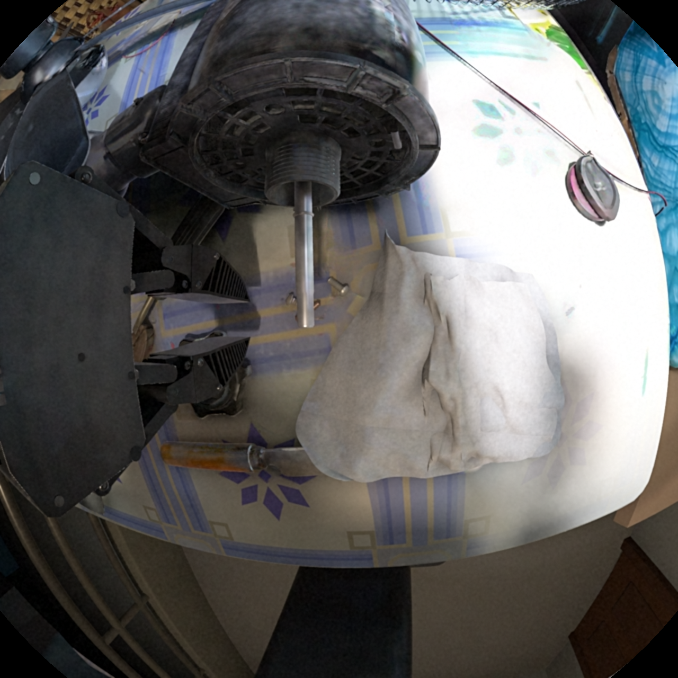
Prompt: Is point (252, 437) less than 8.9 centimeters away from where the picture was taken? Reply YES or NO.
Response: NO

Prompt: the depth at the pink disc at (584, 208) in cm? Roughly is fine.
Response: It's 16 centimeters away.

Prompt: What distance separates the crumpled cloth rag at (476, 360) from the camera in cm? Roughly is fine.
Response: 17 centimeters or so.

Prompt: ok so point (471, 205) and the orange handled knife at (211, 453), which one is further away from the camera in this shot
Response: The orange handled knife at (211, 453) is further away.

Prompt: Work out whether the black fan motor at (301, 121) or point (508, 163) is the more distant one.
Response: Point (508, 163) lies farther out.

